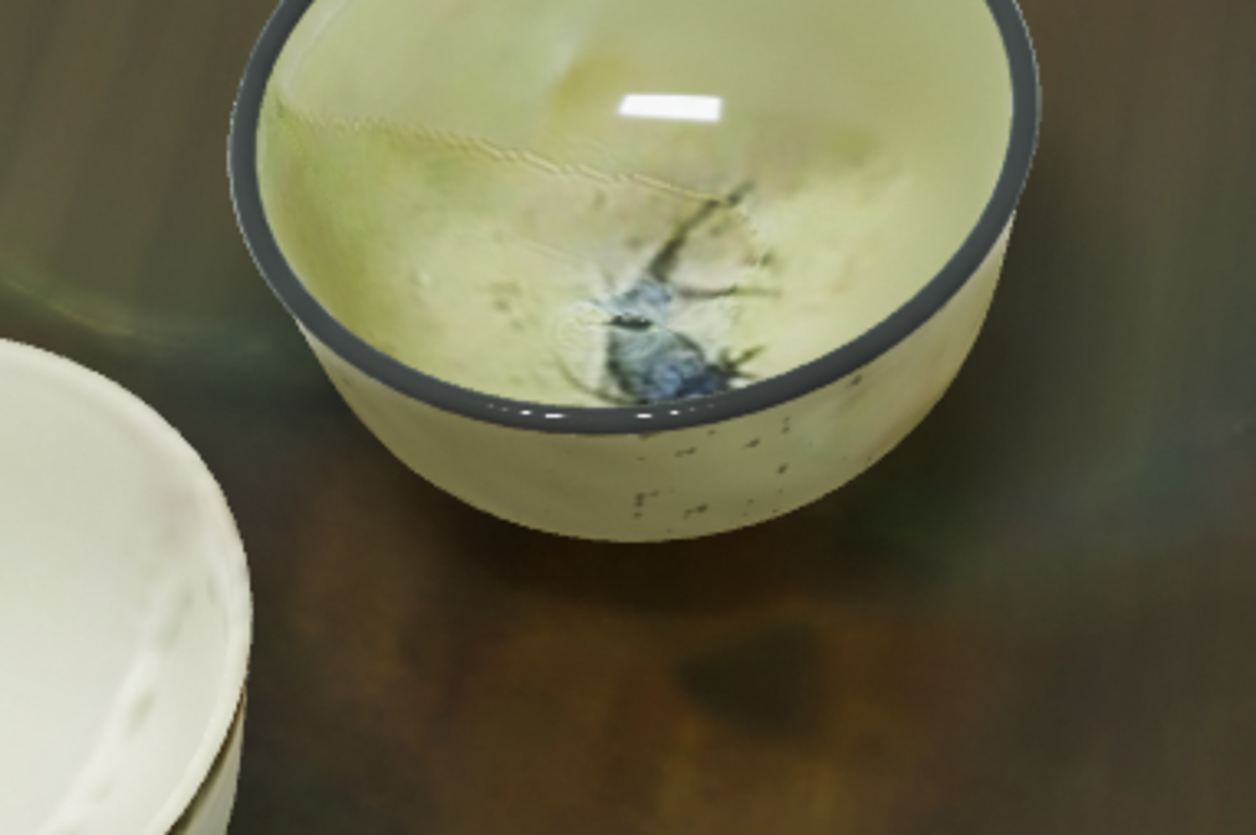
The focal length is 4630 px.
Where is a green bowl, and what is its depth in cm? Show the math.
Position in the image: (590, 100)
Opposite edges: (250, 62), (995, 280)
Apparent size = √((995 - 250)² + (280 - 62)²) = 776 px
Real size ≈ 11.4 cm
Depth = focal length · real size / apparent size = 4630 · 11.4 / 776 = 68.0 cm
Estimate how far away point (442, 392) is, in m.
0.620
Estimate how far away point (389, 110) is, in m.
0.690
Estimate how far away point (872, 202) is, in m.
0.688
